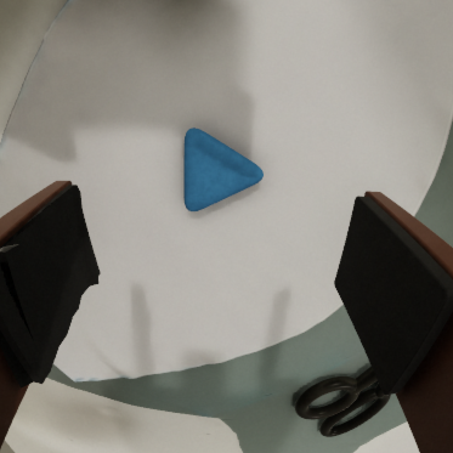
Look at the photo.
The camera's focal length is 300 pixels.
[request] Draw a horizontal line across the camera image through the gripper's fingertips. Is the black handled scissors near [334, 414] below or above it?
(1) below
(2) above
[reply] 1
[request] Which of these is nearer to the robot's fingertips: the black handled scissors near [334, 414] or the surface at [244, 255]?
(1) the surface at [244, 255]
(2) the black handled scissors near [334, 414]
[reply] 1
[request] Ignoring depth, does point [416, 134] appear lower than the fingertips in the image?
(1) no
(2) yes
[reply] 1
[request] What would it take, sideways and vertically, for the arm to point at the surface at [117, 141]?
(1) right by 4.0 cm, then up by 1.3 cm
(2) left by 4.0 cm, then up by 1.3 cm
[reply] 2
